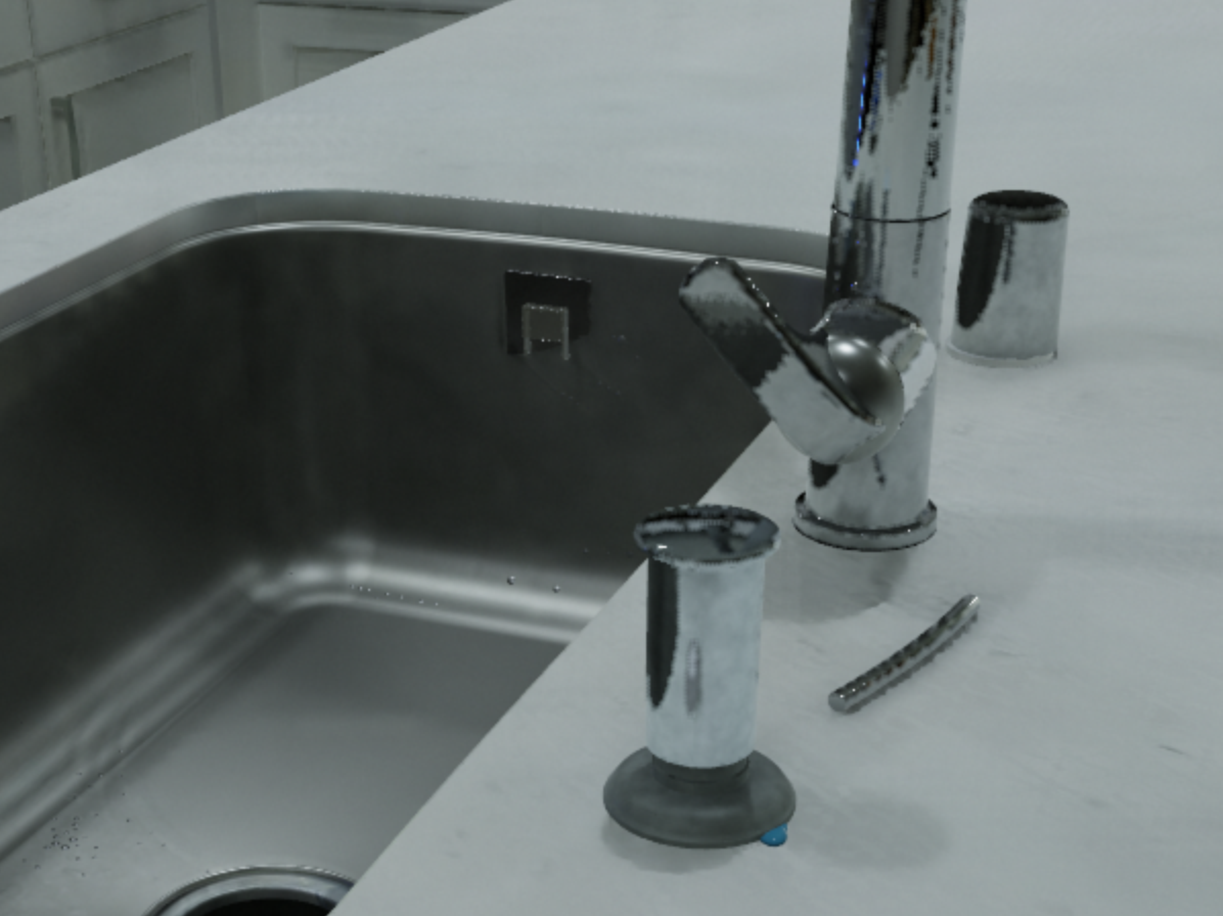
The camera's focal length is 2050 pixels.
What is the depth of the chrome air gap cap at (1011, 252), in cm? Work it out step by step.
Real span ≈ 7.1 cm
Opposite edges: (1002, 357), (1017, 190)
Span in the image = √((1017 − 1002)² + (357 − 190)²) = 168 px
Distance from the camera = focal length × real span ÷ span in the image = 2050 × 7.1 ÷ 168 = 86.6 cm
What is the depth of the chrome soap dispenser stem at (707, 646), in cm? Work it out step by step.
Real span ≈ 6.9 cm
Opposite edges: (707, 503), (707, 766)
Span in the image = 766 − 503 = 263 px
Distance from the camera = focal length × real span ÷ span in the image = 2050 × 6.9 ÷ 263 = 53.8 cm
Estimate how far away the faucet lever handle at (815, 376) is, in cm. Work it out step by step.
Real span ≈ 8.3 cm
Opposite edges: (701, 263), (884, 445)
Span in the image = √((884 − 701)² + (445 − 263)²) = 258 px
Distance from the camera = focal length × real span ÷ span in the image = 2050 × 8.3 ÷ 258 = 65.9 cm
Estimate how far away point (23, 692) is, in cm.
106.8
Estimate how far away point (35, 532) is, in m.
1.06
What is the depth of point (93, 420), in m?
1.09
